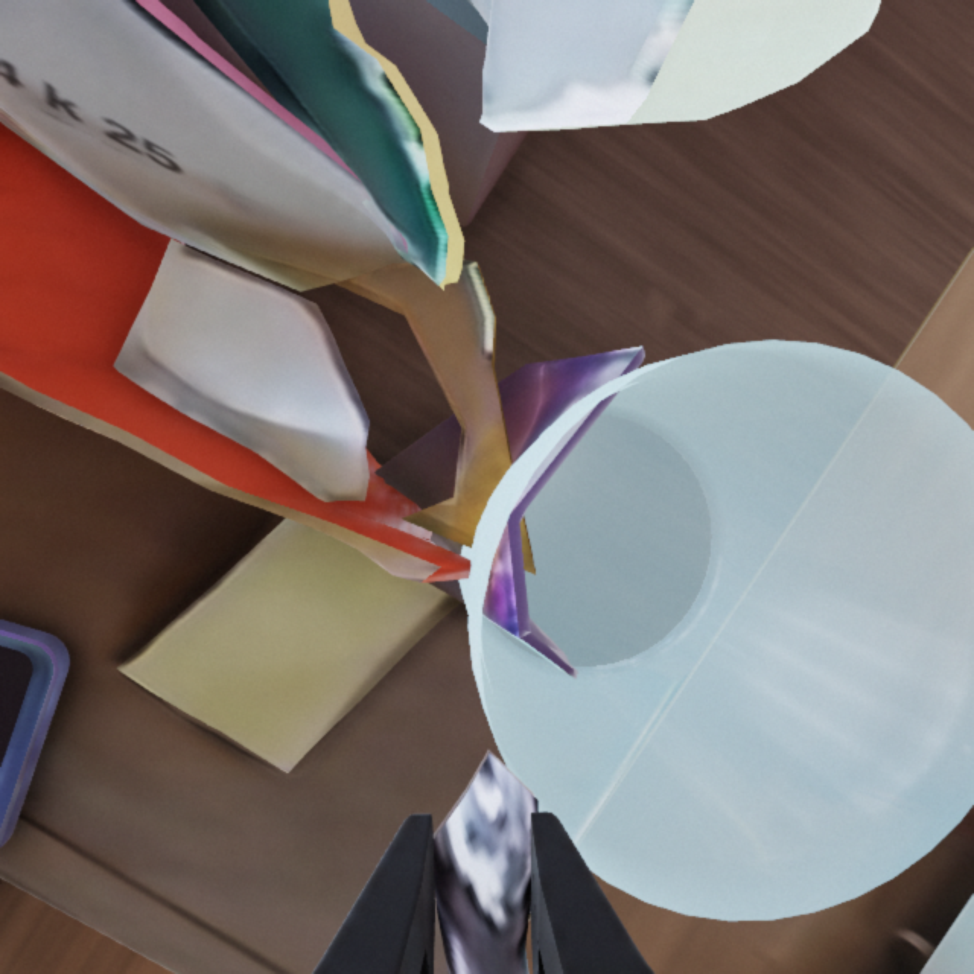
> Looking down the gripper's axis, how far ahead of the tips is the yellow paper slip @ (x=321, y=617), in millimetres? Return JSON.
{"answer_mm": 169}
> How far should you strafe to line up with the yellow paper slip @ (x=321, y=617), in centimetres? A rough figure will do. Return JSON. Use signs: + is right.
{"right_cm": -6}
